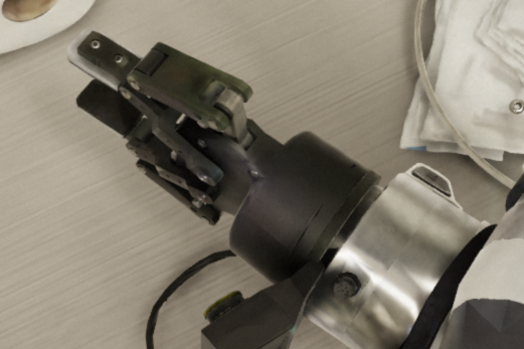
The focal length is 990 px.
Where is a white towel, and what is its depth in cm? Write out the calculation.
Position in the image: (426, 134)
Endpoints: (400, 141), (439, 117)
Size in the image = sqrt((439 - 400)^2 + (141 - 117)^2) = 46 px
Physical size ≈ 2.9 cm
Depth = focal length * physical size / size in the image = 990 * 2.9 / 46 = 62.4 cm
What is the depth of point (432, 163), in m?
0.65
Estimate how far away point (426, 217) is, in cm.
46.2
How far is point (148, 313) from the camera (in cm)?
62.0
